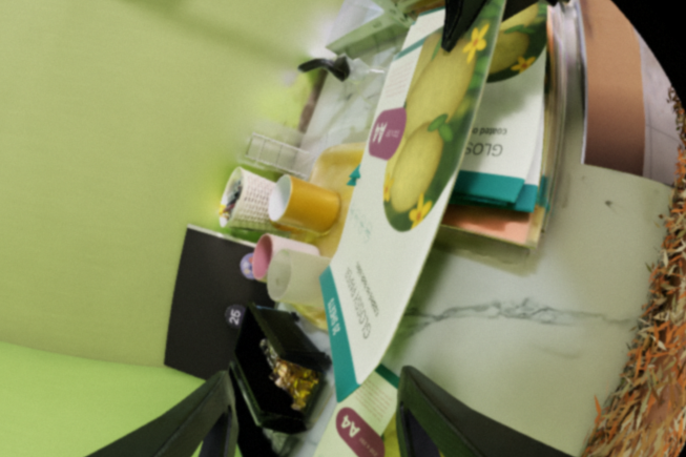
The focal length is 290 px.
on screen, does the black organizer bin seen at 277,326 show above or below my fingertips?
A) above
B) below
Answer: A)
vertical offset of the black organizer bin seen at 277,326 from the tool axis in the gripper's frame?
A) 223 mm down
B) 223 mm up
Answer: A)
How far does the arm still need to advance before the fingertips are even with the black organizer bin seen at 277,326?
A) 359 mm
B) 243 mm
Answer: A)
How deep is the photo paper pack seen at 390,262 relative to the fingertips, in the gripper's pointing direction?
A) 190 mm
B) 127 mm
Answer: B)
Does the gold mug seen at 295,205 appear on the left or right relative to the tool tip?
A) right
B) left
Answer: B)
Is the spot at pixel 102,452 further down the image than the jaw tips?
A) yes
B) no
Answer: A)
